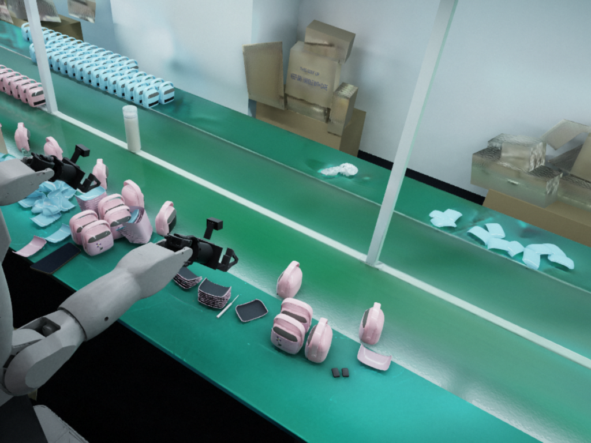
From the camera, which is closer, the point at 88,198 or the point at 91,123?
the point at 88,198

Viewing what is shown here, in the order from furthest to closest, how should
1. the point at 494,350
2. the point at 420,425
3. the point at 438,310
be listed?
the point at 438,310, the point at 494,350, the point at 420,425

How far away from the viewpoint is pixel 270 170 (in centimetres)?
243.6

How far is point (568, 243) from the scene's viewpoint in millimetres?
2192

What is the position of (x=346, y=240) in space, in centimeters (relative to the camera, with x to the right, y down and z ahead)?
(21.9, 8.3, 205.0)

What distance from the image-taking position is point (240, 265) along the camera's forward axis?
1865mm

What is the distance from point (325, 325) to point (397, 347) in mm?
282

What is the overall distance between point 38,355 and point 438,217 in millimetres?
1737

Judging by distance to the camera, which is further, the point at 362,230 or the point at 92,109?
the point at 92,109

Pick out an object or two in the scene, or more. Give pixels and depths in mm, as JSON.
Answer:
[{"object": "light blue curved panel", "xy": [532, 256], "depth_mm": 2031}]

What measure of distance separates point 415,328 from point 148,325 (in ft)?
3.024

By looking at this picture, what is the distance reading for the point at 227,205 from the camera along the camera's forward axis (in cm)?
216.2

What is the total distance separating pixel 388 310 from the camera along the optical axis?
5.765ft

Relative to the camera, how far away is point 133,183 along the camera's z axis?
6.593 ft

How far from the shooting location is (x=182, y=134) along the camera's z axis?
2.636 metres

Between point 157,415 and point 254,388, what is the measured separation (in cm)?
88.3

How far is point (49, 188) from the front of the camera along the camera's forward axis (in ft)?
6.751

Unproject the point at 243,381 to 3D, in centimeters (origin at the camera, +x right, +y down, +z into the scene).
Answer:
(-15.9, 48.8, 145.5)
